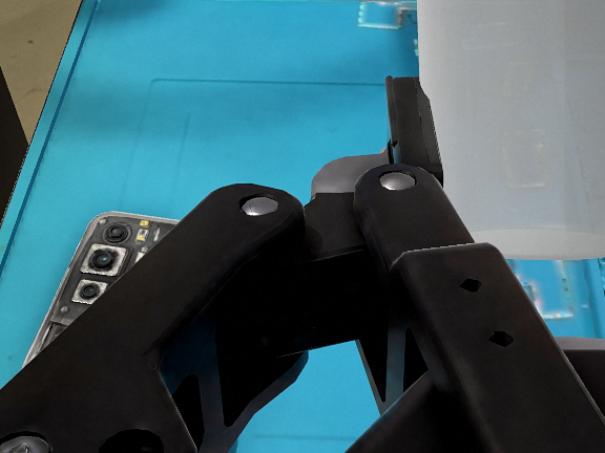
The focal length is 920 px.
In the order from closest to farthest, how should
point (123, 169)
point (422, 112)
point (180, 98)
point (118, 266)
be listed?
point (422, 112) < point (118, 266) < point (123, 169) < point (180, 98)

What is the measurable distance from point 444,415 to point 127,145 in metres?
0.303

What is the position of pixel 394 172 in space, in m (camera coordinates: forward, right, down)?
(0.126, 0.013, -0.007)

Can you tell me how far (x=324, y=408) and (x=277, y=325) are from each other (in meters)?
0.177

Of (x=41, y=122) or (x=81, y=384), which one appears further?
(x=41, y=122)

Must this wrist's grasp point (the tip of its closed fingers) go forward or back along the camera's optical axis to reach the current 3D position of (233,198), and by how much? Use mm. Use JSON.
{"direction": "back", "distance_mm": 47}

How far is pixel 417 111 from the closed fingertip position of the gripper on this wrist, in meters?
0.028

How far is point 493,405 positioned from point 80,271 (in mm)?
259

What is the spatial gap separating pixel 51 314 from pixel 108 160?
8.0 centimetres

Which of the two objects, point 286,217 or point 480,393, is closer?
point 480,393

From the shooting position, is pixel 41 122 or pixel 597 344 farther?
pixel 41 122

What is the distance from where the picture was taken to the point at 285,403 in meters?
0.295

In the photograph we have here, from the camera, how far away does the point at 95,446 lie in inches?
3.30

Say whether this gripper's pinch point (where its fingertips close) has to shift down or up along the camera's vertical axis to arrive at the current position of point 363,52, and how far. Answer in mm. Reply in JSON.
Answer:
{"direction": "up", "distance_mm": 59}

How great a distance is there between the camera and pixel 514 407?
81 millimetres

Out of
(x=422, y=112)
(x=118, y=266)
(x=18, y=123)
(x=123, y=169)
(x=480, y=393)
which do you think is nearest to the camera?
(x=480, y=393)

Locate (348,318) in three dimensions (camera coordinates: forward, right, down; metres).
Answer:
(0.125, 0.006, 0.012)

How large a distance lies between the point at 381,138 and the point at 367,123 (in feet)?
0.036

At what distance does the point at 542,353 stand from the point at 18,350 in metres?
0.256

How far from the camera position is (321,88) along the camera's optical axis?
1.295ft

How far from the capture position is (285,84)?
1.303 feet

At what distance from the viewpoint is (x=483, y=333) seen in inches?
3.53

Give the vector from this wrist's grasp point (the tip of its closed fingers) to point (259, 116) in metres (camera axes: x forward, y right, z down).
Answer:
(0.217, -0.057, -0.027)

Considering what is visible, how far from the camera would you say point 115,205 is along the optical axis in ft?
1.162

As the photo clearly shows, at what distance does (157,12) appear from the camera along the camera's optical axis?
434 millimetres

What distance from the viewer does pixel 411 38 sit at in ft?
1.363

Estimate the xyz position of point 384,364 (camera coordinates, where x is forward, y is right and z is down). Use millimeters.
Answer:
(126, 11, 19)
